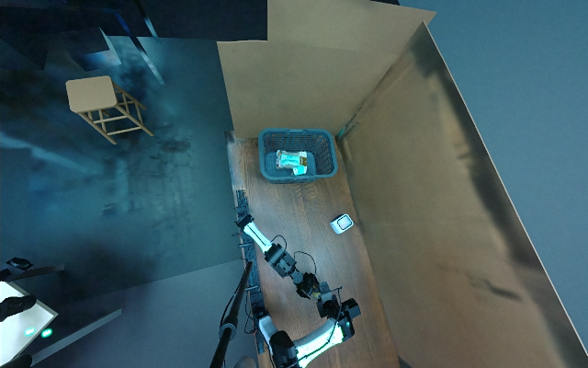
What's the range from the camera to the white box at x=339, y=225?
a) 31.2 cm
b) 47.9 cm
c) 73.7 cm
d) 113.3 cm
d) 113.3 cm
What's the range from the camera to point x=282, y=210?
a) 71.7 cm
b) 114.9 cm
b) 114.9 cm
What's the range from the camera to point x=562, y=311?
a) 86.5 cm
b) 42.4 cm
b) 42.4 cm
